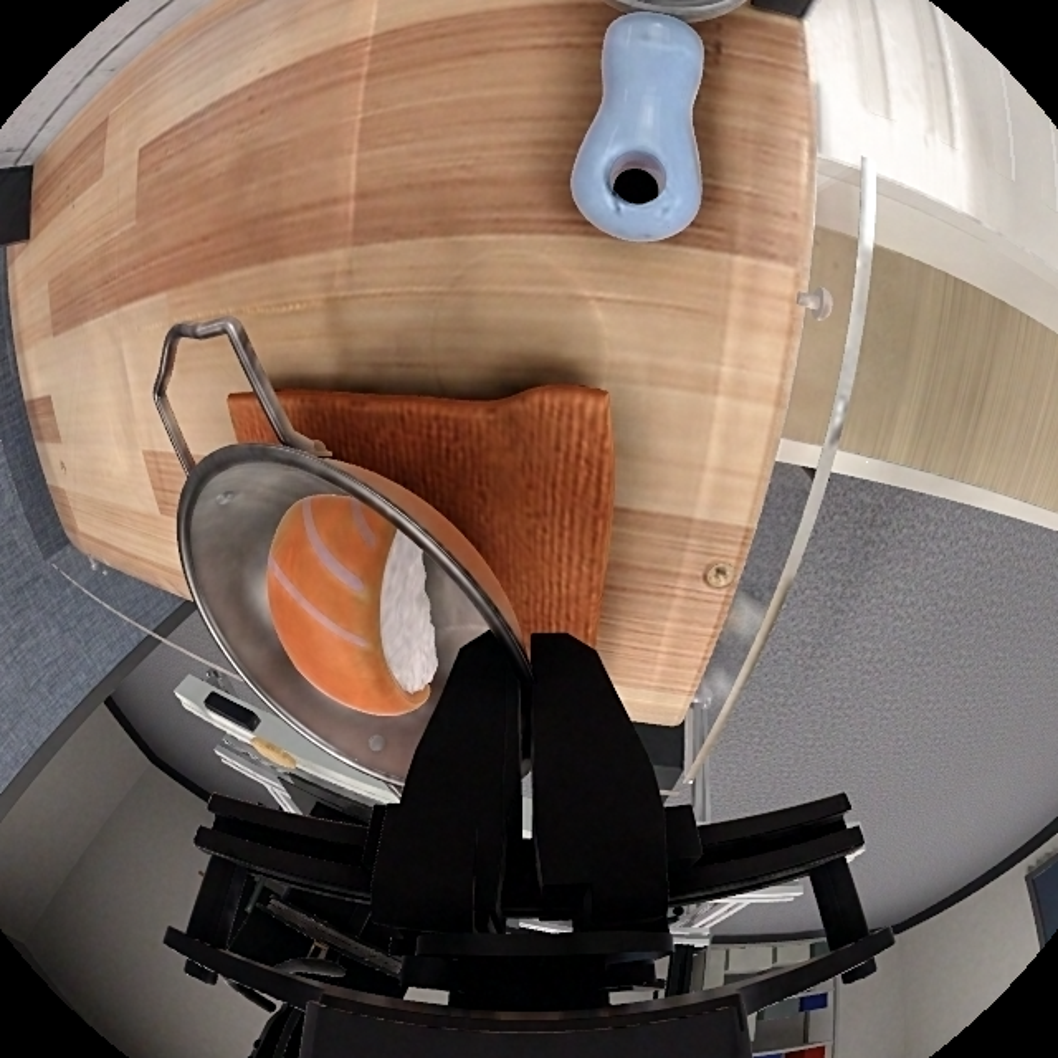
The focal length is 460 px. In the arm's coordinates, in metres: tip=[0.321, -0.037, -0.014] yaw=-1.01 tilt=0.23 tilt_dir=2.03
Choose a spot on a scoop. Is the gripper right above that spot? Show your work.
Scoop: at (657, 80)
Going straight down, the gripper lands at: (552, 594)
Error right in the image ≈ 0.018 m
Error up in the image ≈ 0.107 m
Image right, in the arm's axes = (cos(yaw), sin(yaw)) = (cos(-1.01), sin(-1.01)) = (0.532, -0.847)
Image up, in the arm's axes = (-sin(yaw), cos(yaw)) = (0.847, 0.532)
Move = error right × image right + error up × image up = 0.018 × (0.532, -0.847) + 0.107 × (0.847, 0.532) = (0.100, 0.042) m
Target = tip + move = (0.321, -0.037) + (0.100, 0.042) = (0.421, 0.005) m
Length of the move = √(0.100² + 0.042²) = 0.108 m
Lined up (within 0.02 m)? 0.108 ≥ 0.02, so no
